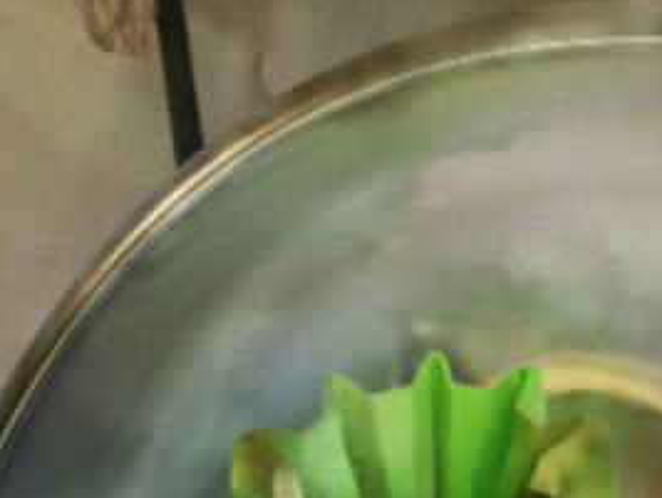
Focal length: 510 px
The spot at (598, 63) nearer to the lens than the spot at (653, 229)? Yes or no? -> yes
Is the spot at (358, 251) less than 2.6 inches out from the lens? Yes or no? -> no
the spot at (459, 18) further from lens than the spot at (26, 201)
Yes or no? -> no
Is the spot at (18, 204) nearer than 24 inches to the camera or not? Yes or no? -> yes
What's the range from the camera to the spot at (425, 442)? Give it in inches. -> approximately 4.4 inches
